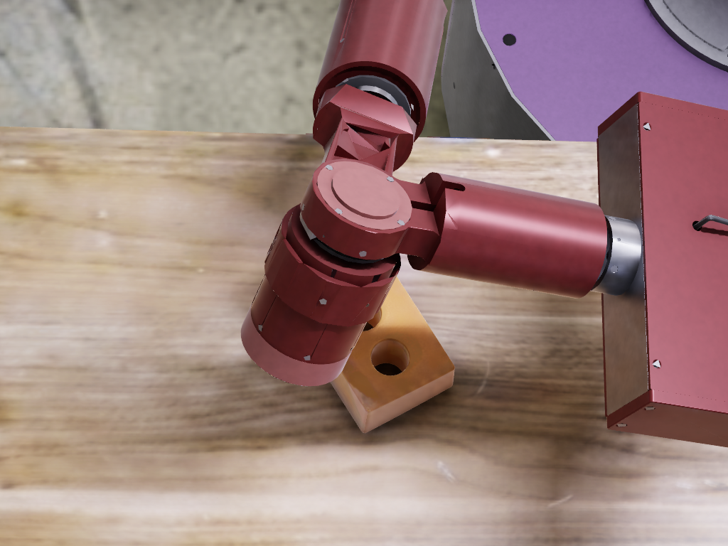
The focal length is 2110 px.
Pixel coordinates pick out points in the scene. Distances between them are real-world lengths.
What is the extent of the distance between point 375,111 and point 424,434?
186mm

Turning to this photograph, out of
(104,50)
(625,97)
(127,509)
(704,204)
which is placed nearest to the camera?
(704,204)

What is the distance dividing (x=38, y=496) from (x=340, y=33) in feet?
0.962

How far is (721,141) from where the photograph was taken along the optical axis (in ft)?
3.410

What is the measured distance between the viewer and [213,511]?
112.0 cm

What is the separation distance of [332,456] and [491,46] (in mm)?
800

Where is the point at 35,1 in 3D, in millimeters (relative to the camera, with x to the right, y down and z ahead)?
(-345, -285, 2217)

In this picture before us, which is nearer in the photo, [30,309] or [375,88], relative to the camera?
[375,88]

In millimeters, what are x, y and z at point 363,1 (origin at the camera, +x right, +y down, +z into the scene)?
(0, -146, 1131)

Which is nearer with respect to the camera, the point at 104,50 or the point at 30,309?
the point at 30,309

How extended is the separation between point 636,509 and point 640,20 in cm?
83.5

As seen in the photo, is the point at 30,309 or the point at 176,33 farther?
the point at 176,33

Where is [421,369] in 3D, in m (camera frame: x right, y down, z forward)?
(0.031, 0.051, 1.115)

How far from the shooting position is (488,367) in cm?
115.9

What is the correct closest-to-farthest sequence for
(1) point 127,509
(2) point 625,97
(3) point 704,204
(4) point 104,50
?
(3) point 704,204 → (1) point 127,509 → (2) point 625,97 → (4) point 104,50

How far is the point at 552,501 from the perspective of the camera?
1.131m

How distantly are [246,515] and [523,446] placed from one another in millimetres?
155

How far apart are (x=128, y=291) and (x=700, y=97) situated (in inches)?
32.60

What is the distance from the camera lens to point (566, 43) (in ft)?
6.136

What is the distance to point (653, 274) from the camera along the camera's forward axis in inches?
39.16

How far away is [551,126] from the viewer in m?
1.838

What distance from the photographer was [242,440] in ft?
3.728

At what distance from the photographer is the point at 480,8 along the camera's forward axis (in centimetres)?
188.0
